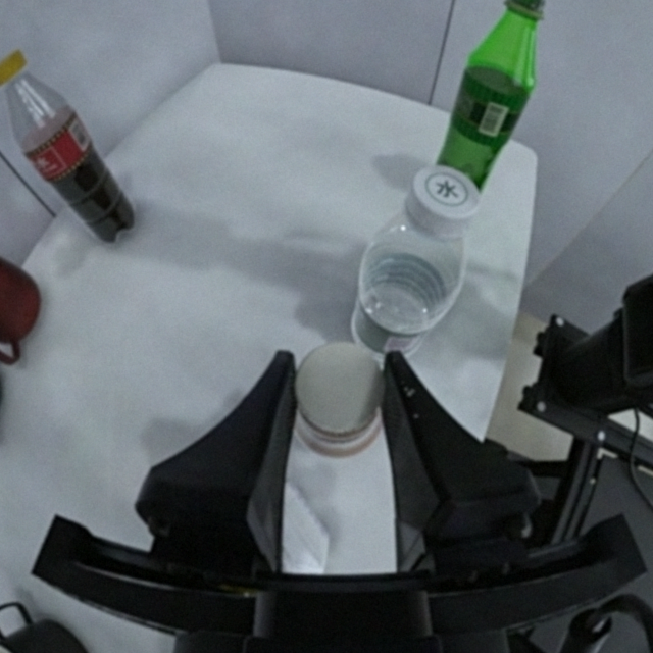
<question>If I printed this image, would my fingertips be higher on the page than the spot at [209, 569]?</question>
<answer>Yes.</answer>
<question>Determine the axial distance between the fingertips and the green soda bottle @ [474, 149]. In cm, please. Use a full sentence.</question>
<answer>Looking down the gripper's axis, the fingertips are behind the green soda bottle @ [474, 149] by 21.5 cm.</answer>
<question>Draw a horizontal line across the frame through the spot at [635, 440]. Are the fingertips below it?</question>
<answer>No.</answer>
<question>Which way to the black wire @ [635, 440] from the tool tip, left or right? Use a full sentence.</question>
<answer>In this image, the black wire @ [635, 440] sits on the gripper's right.</answer>
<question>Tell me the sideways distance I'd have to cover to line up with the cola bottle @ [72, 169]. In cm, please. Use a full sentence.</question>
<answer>I need to move sideways to line up with the cola bottle @ [72, 169], and the move is 23.6 cm to the left.</answer>
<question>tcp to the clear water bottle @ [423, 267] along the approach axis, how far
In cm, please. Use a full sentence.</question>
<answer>For the fingertips to be even with the clear water bottle @ [423, 267], the arm must advance 5.1 cm.</answer>
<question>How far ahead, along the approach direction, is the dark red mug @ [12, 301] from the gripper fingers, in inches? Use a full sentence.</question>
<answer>Counting only the direction the gripper points, the dark red mug @ [12, 301] is ahead of the jaw tips by 4.8 in.</answer>
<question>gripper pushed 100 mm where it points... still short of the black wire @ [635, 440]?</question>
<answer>No.</answer>
